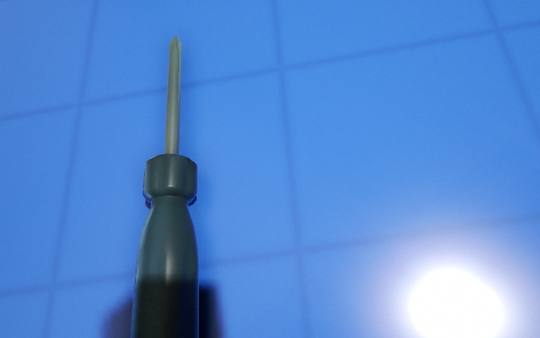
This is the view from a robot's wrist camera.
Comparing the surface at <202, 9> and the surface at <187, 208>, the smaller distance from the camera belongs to the surface at <187, 208>.
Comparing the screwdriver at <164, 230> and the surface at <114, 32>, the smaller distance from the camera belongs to the screwdriver at <164, 230>.
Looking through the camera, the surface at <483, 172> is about 146 millimetres away.
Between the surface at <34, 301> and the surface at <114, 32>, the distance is 141 millimetres.
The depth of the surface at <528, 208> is 139 millimetres.
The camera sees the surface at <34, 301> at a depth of 150 millimetres.
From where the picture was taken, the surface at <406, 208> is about 145 millimetres away.
